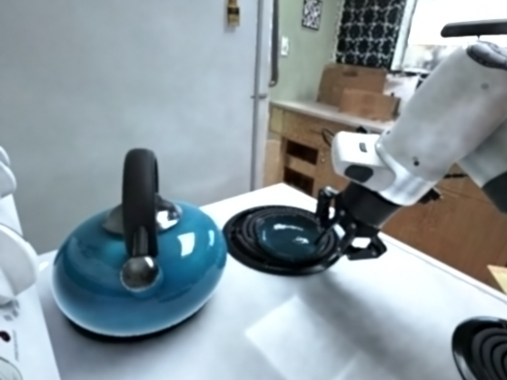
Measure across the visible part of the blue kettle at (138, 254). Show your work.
Actual size ≈ 17.6 cm
Edges: (88, 218), (205, 302)
Apparent size = √((205 - 88)² + (302 - 218)²) = 144 px
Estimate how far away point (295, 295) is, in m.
0.417
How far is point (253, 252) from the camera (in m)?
0.487
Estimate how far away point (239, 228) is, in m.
0.579
